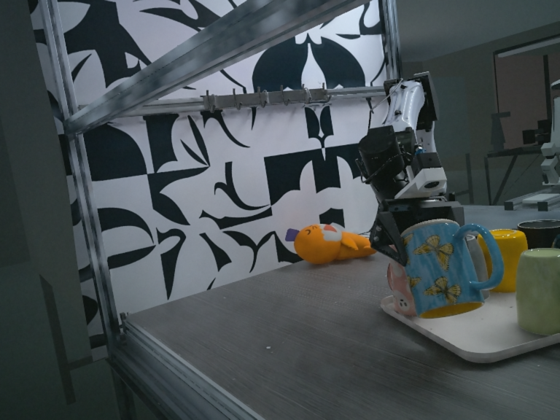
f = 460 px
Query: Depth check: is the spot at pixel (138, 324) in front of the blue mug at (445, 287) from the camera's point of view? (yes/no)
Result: no
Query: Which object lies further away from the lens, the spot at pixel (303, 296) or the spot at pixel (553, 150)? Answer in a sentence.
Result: Between the spot at pixel (303, 296) and the spot at pixel (553, 150), the more distant from the lens is the spot at pixel (553, 150).
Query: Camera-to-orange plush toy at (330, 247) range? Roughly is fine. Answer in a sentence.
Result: The distance between the lens and the orange plush toy at (330, 247) is 115 centimeters.
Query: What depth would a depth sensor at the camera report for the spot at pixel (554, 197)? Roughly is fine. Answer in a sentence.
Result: From where the picture was taken, the spot at pixel (554, 197) is about 150 centimeters away.
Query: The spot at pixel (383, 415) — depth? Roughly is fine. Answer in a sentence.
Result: In this image, the depth of the spot at pixel (383, 415) is roughly 51 centimeters.
